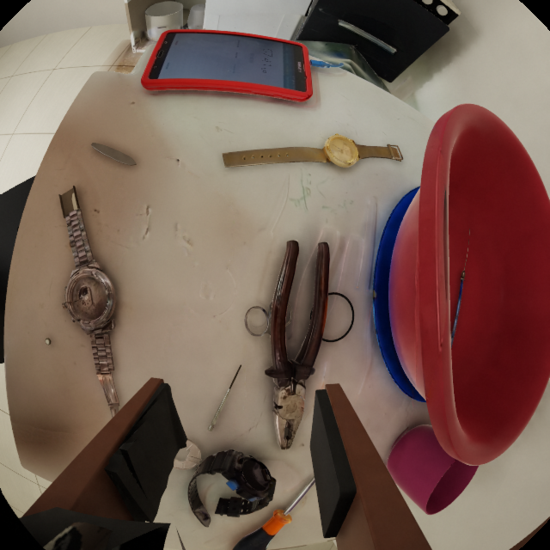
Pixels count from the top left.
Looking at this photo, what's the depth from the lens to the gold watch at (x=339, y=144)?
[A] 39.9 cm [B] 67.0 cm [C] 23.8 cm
C
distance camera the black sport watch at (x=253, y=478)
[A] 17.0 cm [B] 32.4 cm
A
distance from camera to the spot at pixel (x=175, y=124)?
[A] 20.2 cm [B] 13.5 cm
A
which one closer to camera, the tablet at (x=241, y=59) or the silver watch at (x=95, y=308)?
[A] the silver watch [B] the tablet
A
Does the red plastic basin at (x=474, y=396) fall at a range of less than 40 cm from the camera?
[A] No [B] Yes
B
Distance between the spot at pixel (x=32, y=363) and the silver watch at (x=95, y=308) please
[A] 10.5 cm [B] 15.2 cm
A
